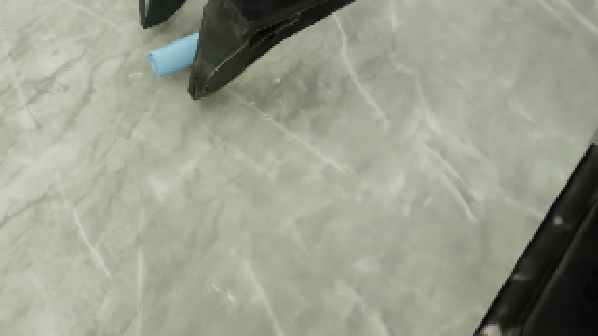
[request] Distance of the blue pen cap at (x=181, y=50) from the lens? Answer in a sentence.
[reply] It's about 290 mm away.
[request] Say which is more distant from the camera: pixel (x=200, y=183) or pixel (x=532, y=77). Answer in a sentence.
[reply] Pixel (x=532, y=77) lies farther out.
[request] Now find how far the blue pen cap at (x=181, y=50) is from pixel (x=522, y=293). Tell me briefly.
[reply] ~176 mm
[request] Of the two, pixel (x=19, y=299) and pixel (x=522, y=293), which is closest to the camera? Answer in a sentence.
[reply] Pixel (x=19, y=299) is closer.
[request] How far apart, point to point, are pixel (x=532, y=77) and pixel (x=102, y=258)? Answer in a sentence.
[reply] It's about 226 mm.
[request] How much farther than pixel (x=102, y=258) is pixel (x=590, y=177) from the camera? Tell me briefly.
[reply] Approximately 61 mm.
[request] How far are pixel (x=590, y=177) and pixel (x=331, y=113) from each other? Tell me briefly.
[reply] approx 123 mm
[request] How far off is pixel (x=331, y=113) from whoever took this picture? Answer in a sentence.
[reply] It's about 305 mm away.
